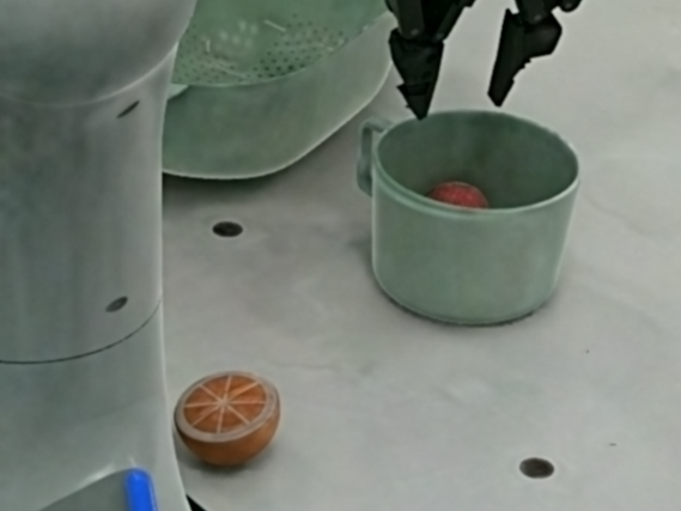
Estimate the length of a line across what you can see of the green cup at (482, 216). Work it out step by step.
Actual size ~ 11.9 cm
Opposite edges: (372, 216), (571, 216)
Apparent size = 571 - 372 = 199 px
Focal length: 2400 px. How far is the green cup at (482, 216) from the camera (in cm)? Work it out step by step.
Distance from the camera = focal length * actual size / apparent size = 2400 * 11.9 / 199 = 143.5 cm
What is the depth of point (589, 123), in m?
1.66
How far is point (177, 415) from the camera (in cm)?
129.6
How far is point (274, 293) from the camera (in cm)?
145.5
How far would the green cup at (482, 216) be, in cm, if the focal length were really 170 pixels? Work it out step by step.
Distance from the camera = focal length * actual size / apparent size = 170 * 11.9 / 199 = 10.2 cm
